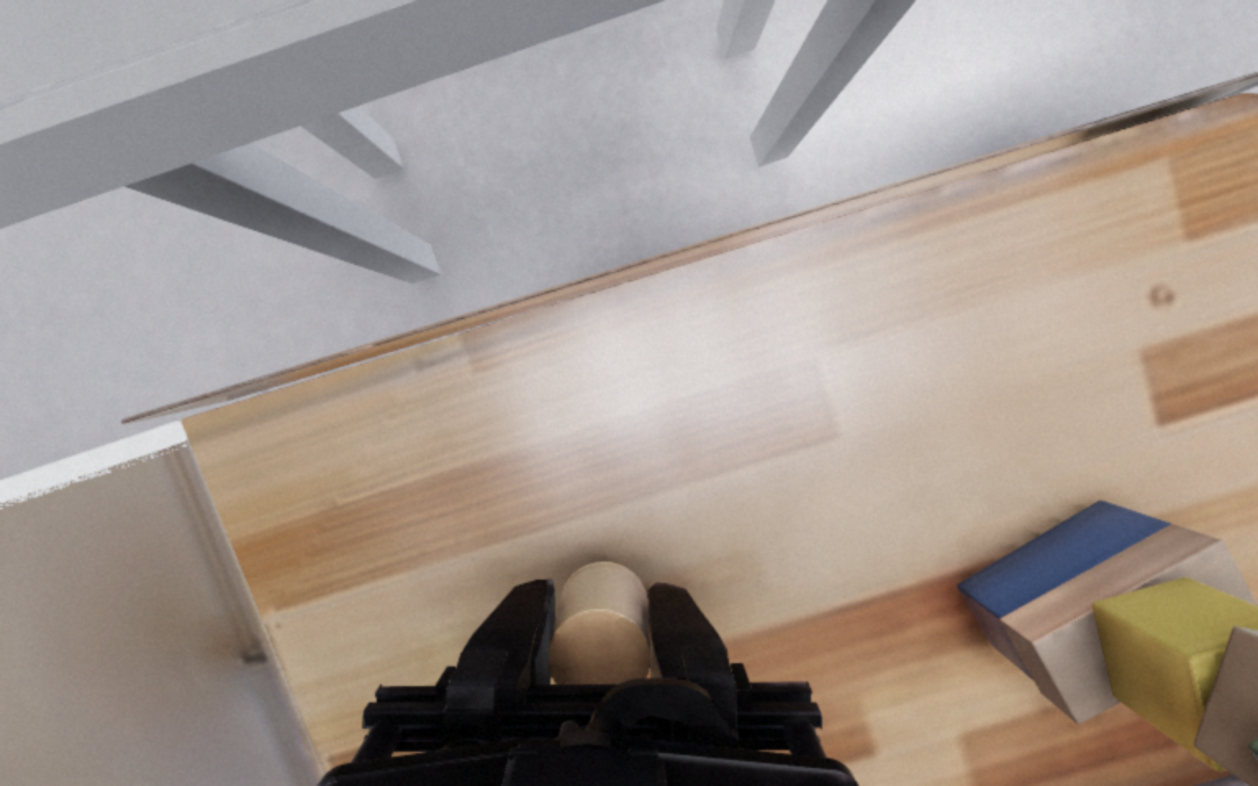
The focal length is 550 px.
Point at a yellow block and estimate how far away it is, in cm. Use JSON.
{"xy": [1157, 642], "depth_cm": 13.4}
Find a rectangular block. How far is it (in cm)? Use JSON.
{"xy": [1057, 668], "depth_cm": 15.6}
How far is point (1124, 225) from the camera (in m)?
0.19
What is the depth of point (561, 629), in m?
0.15
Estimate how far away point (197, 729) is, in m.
0.21
